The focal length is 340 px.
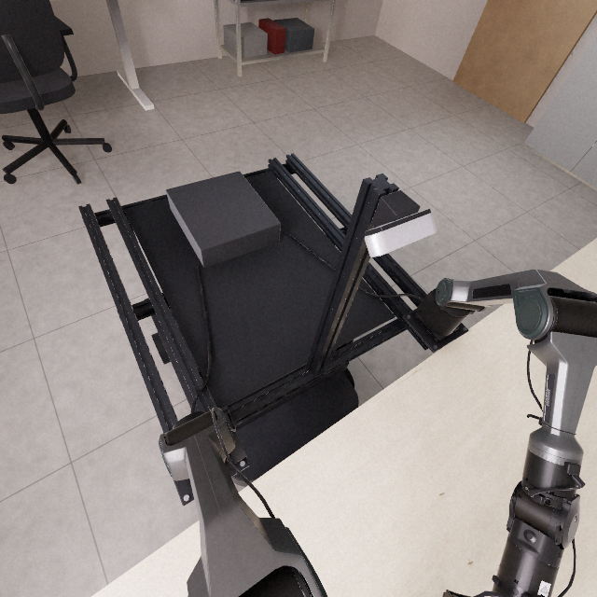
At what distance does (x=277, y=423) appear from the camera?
4.041 ft

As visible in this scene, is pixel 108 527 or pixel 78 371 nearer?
pixel 108 527

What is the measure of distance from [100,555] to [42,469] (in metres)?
0.374

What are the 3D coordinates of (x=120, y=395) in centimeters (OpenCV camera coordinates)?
(-73.3, 40.2, 141.6)

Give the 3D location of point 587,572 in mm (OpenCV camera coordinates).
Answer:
(505, 479, 601)

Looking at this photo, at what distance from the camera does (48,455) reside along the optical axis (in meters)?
1.266

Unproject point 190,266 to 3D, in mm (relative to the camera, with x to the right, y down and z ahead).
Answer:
(-285, -85, 909)

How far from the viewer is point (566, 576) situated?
1.951 ft

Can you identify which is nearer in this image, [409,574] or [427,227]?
[427,227]

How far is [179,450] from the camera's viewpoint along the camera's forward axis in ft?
1.489

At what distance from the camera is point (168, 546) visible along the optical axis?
0.560 meters

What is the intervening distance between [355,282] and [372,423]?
35.2cm

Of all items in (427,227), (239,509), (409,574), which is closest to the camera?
(239,509)

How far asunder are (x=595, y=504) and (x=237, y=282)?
2.916 feet

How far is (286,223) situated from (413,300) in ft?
1.425

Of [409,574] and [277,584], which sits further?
[409,574]

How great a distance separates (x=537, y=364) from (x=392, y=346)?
2.844 ft

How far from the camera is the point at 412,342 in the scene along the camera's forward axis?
1718mm

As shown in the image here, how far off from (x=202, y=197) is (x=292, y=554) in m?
0.890

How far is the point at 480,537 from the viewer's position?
2.014 ft

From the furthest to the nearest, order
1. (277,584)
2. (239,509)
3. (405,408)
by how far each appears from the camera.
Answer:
1. (405,408)
2. (239,509)
3. (277,584)

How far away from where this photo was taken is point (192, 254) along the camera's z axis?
933 millimetres

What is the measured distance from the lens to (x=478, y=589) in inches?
22.48
